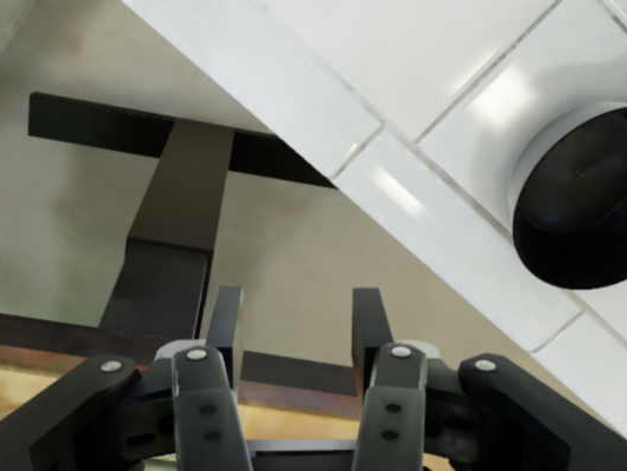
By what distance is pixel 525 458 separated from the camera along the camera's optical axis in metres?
0.15

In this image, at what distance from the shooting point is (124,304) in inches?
28.14

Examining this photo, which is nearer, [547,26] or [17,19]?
[547,26]

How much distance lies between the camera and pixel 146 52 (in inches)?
48.67

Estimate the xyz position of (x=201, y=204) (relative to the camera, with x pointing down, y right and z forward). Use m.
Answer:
(-0.040, -0.144, 0.952)

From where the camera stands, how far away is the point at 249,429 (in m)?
0.59

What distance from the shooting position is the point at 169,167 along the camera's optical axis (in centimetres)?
104.4

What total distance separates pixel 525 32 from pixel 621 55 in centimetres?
4.7

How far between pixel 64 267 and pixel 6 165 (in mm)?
221

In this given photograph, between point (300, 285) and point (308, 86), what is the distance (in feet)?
3.63

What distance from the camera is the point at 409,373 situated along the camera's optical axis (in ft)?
0.53

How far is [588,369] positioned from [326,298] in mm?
1041

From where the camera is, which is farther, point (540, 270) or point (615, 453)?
point (540, 270)

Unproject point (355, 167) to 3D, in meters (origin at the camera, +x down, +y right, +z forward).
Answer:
(-0.033, 0.021, 0.365)

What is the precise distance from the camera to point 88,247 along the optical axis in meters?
1.39

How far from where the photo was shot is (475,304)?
40.4cm

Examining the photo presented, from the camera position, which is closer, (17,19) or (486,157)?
(486,157)
